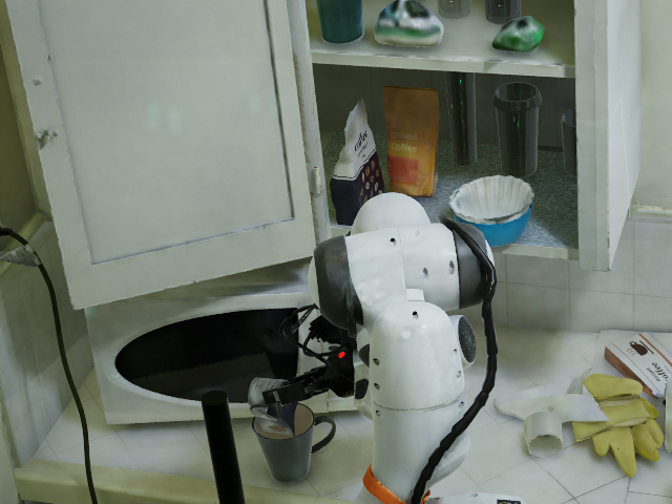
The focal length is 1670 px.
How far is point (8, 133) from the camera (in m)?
2.629
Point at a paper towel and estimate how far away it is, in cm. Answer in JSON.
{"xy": [555, 397], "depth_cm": 268.3}
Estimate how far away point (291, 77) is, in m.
2.416
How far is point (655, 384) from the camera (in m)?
2.753
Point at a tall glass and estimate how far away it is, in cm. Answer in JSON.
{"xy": [461, 90], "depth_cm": 263.8}
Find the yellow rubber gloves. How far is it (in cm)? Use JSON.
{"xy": [625, 415], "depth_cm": 265.0}
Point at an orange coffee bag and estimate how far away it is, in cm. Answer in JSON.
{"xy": [404, 134], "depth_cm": 259.6}
